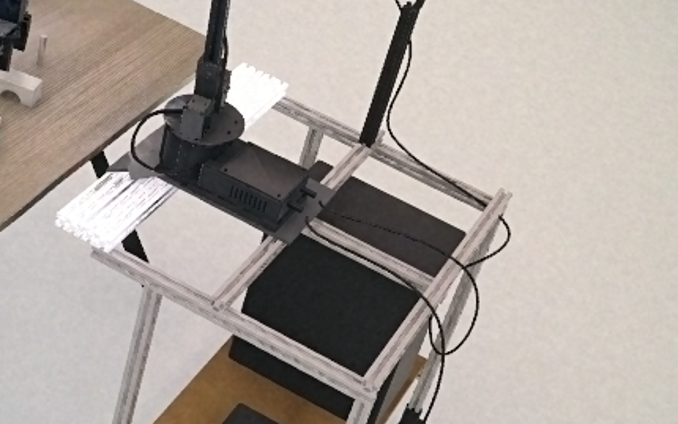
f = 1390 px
What's the depth of the natural wooden arch block at x=21, y=84 in this frame? Report lengths in m. -> 1.85 metres.
What's the depth of the surface at x=454, y=193 in this frame? Report lengths in m. -> 2.05 metres.
What's the depth of the surface at x=423, y=282 in this frame? Report lengths in m. -> 1.84 metres.
What's the depth of the surface at x=196, y=423 in this frame? Report lengths in m. -> 1.99 metres.
What's the depth of the surface at x=349, y=352 in this frame? Report lengths in m. -> 2.01 metres.
What's the depth of the surface at x=270, y=412 in this frame? Report lengths in m. -> 2.05 metres.
